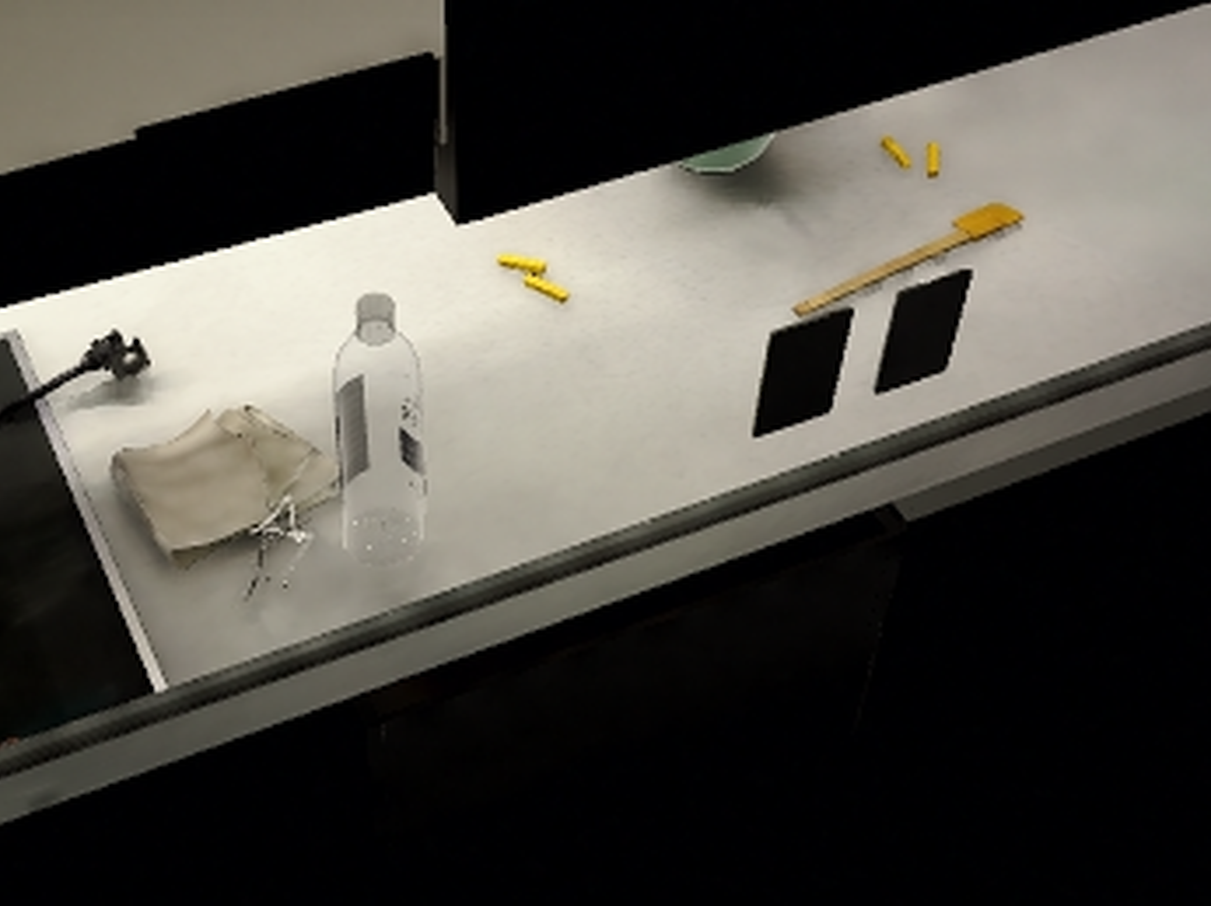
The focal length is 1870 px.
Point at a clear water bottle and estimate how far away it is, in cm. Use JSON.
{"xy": [383, 522], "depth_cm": 160.4}
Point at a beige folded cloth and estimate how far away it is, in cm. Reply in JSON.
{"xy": [208, 487], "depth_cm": 169.6}
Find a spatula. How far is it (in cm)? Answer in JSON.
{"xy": [981, 225], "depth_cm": 193.0}
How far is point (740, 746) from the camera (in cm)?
187.9
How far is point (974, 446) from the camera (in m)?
1.68
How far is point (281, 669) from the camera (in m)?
1.46
